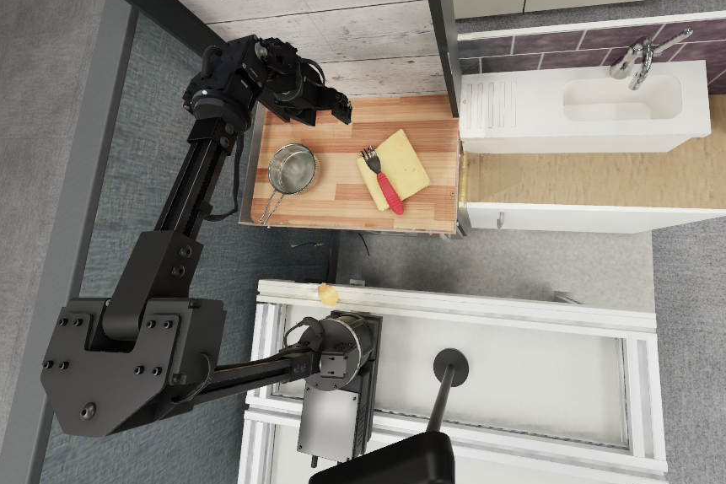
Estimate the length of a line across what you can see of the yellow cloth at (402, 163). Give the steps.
Actual size ≈ 6.7 cm
Edges: (384, 173), (417, 156)
Size in pixels = √((417 - 384)² + (173 - 156)²) = 37 px
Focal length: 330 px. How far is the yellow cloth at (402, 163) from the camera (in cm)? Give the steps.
Depth = focal length × actual size / size in pixels = 330 × 6.7 / 37 = 59.8 cm
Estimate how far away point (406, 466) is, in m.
0.181
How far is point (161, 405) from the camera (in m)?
0.207
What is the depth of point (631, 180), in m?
0.621
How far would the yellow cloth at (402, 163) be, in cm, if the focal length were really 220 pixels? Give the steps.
Depth = focal length × actual size / size in pixels = 220 × 6.7 / 37 = 39.8 cm
